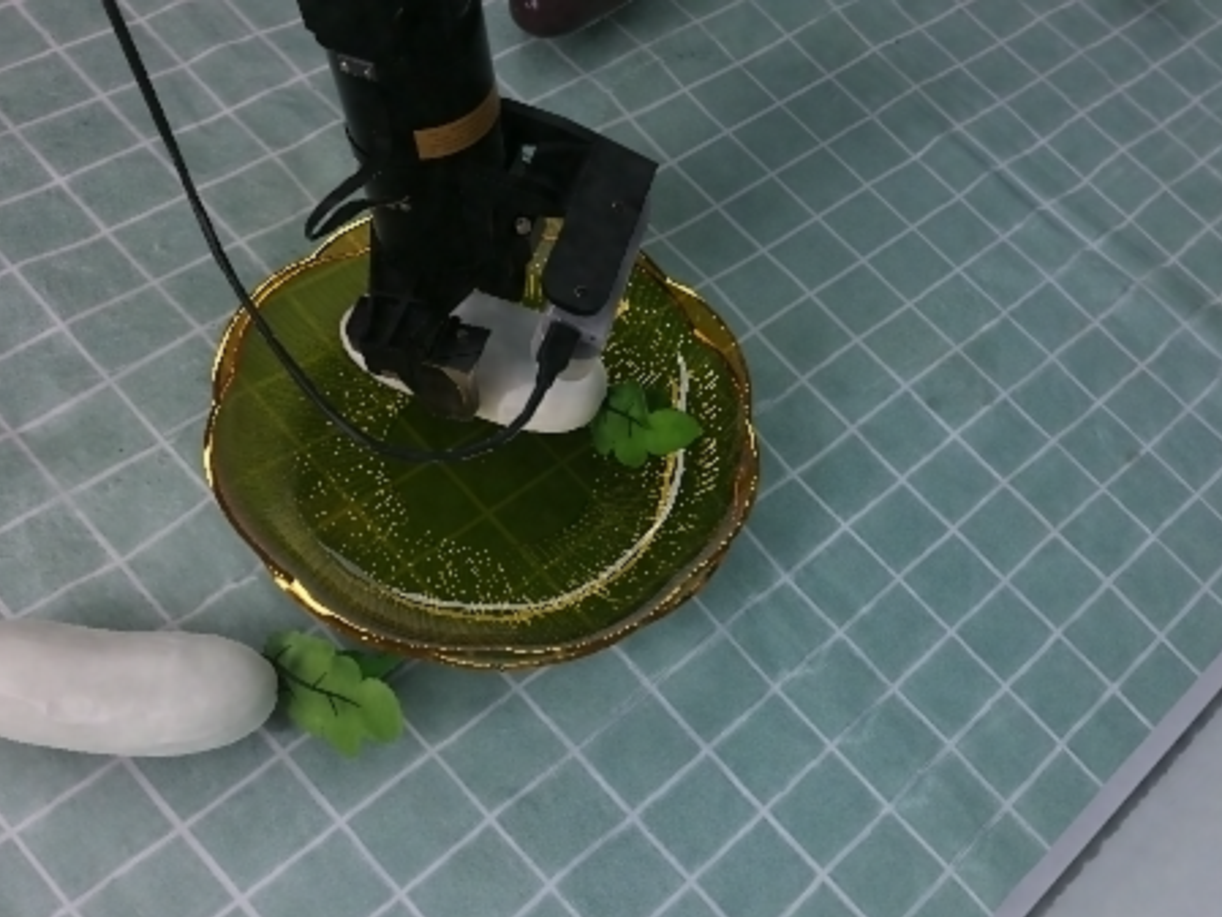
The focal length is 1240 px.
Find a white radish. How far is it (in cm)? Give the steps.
Pixel: (131, 695)
Endpoints: (161, 756), (167, 631)
Apparent size = sqrt((167 - 161)^2 + (756 - 631)^2) = 125 px
Physical size: about 4.9 cm
Distance = focal length * physical size / apparent size = 1240 * 4.9 / 125 = 48.6 cm
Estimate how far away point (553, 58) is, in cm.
75.4
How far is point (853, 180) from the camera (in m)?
0.773
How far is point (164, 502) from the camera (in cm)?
56.4
